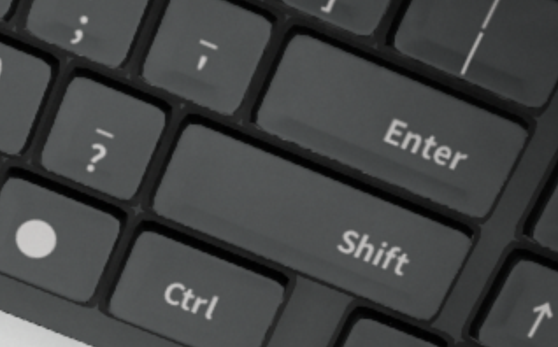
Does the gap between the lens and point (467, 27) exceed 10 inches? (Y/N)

N

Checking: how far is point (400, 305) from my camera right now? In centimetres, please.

About 19.1 centimetres

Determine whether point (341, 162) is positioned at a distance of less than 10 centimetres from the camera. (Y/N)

N

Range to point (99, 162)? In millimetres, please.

About 182 millimetres

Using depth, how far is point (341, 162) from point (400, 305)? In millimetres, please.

About 27 millimetres

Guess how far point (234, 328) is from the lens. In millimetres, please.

About 191 millimetres

